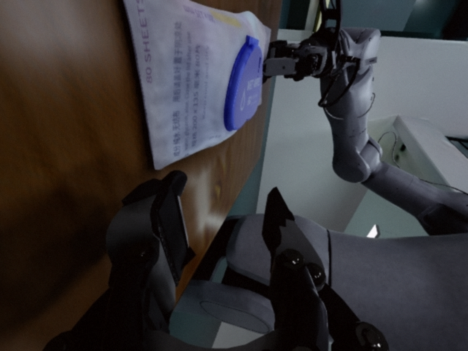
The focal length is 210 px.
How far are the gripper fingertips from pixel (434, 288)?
412 mm.

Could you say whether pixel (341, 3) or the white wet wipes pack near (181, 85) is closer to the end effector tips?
The white wet wipes pack near (181, 85).

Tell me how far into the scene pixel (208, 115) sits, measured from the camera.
161 mm.

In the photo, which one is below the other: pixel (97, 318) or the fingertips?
Pixel (97, 318).

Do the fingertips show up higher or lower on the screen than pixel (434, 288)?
Higher.

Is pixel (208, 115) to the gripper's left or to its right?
Left.

